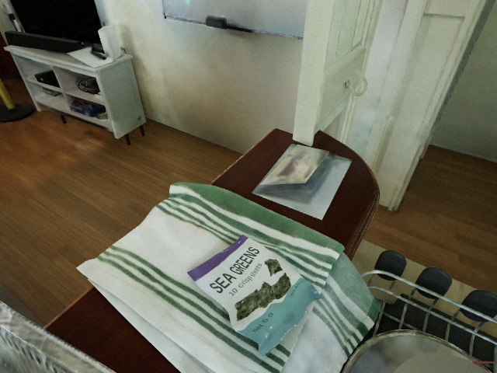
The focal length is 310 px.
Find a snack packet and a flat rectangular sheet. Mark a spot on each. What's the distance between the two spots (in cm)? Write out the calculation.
Snack packet: pixel (271, 308), depth ≈ 31.3 cm
Flat rectangular sheet: pixel (304, 182), depth ≈ 54.9 cm
Gap across the image ≈ 15.3 cm
Depth gap = 54.9 - 31.3 = 23.6 cm
Straight-line distance = √(gap across the image² + depth gap²) = √(15.3² + 23.6²) = 28.1 cm
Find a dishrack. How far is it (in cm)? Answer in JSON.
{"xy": [442, 281], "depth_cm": 43.3}
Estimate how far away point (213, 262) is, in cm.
38.0
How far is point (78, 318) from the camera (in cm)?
36.4
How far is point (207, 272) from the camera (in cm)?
37.6
